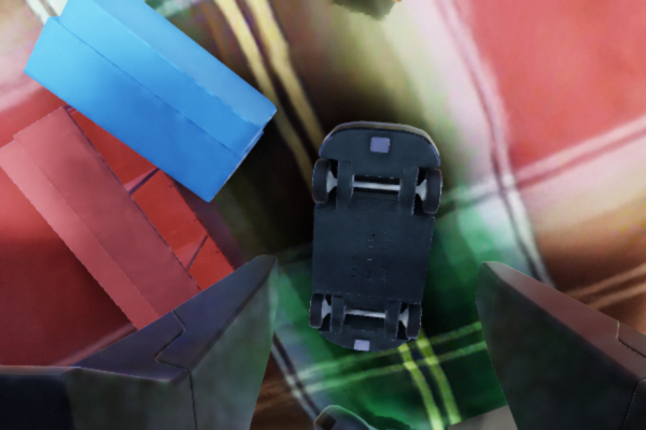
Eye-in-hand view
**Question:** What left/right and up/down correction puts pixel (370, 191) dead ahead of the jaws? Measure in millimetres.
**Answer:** Left by 2 mm and up by 19 mm

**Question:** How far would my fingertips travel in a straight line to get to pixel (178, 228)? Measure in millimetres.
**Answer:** 58 mm

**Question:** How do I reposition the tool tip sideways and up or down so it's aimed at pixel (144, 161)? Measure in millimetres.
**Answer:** Left by 59 mm and up by 22 mm

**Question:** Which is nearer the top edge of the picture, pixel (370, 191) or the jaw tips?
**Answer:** Pixel (370, 191)

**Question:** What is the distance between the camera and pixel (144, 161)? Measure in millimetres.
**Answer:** 125 mm

